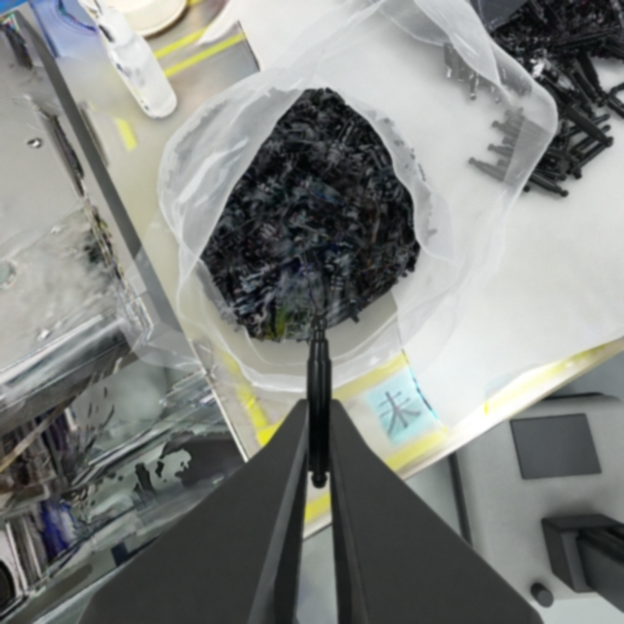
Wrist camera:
- Is the spot at pixel (536, 175) nearer the camera than the spot at pixel (466, 476) is? (Y/N)
- Y
- For this image, determine the depth of the loose black connector seen at (609, 102).
- The z-distance from the camera to the loose black connector seen at (609, 102) is 304 mm.
- dist the loose black connector seen at (609, 102) to the spot at pixel (594, 424)?
- The distance separating the loose black connector seen at (609, 102) and the spot at pixel (594, 424) is roughly 912 mm.
- So how far away from us is the spot at pixel (585, 101) in this picture?
- The camera is separated from the spot at pixel (585, 101) by 305 mm.
- What distance separates the spot at pixel (323, 114) from the camera?
- Looking through the camera, the spot at pixel (323, 114) is about 248 mm away.
- How distant is the spot at pixel (466, 476) from the spot at pixel (373, 563)?
- The real-world distance between the spot at pixel (373, 563) and the spot at pixel (466, 476) is approximately 1047 mm.
- how far away is the spot at pixel (594, 424) from the camera in this shot
- The camera's distance to the spot at pixel (594, 424) comes out to 902 mm.
- How far into the scene is the spot at pixel (373, 563), counting from the camera?
- The spot at pixel (373, 563) lies at roughly 43 mm from the camera.
